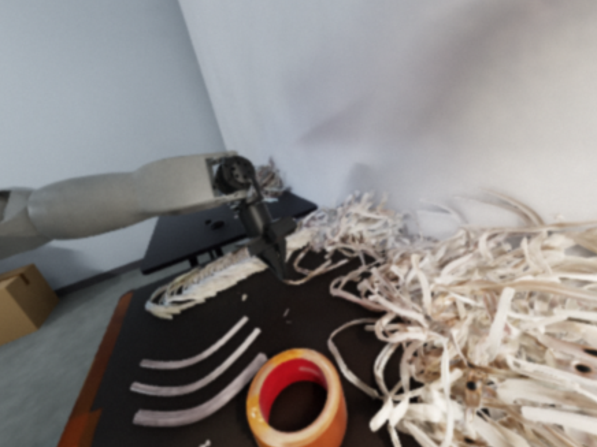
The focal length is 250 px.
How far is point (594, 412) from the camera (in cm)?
15.8
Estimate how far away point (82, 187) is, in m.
0.399
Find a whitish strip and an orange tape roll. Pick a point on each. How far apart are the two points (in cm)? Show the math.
Whitish strip: pixel (347, 373), depth ≈ 30.3 cm
Orange tape roll: pixel (316, 444), depth ≈ 22.3 cm
Offset in the image plane ≈ 4.5 cm
Depth offset = 30.3 − 22.3 = 8.0 cm
Straight-line distance = √(offset in the image plane² + depth offset²) = √(4.5² + 8.0²) = 9.2 cm
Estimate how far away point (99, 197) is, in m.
0.398
